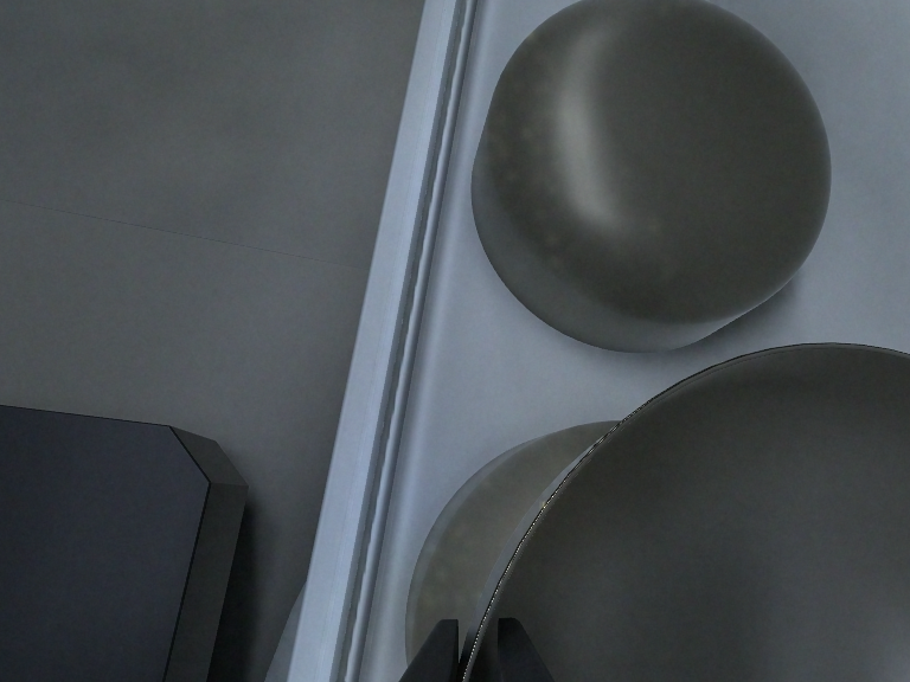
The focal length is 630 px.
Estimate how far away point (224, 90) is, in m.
1.154
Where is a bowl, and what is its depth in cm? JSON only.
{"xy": [625, 233], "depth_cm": 19.1}
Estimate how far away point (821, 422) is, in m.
0.124
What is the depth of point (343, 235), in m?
1.134
